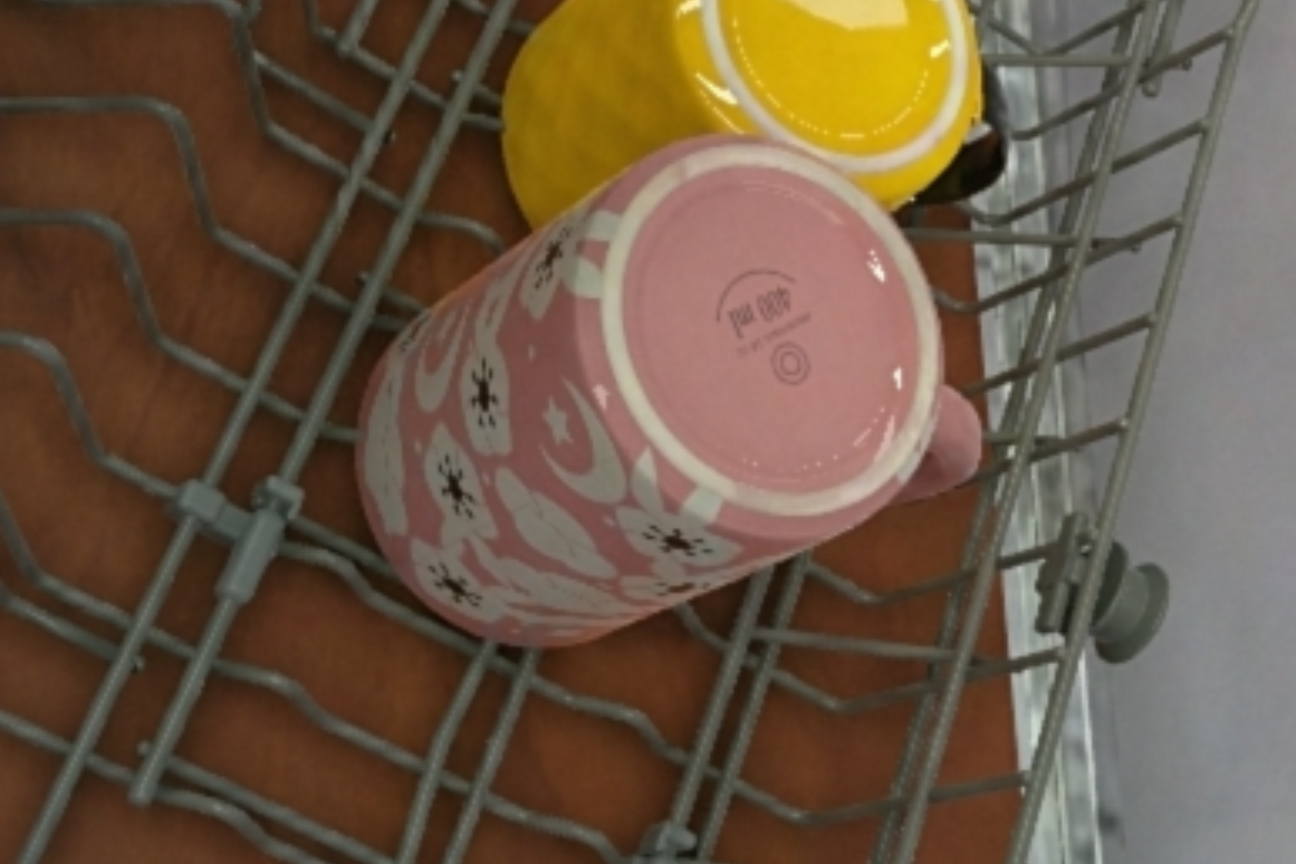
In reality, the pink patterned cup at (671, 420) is 0.081m wide.
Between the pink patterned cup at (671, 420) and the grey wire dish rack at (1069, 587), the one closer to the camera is the pink patterned cup.
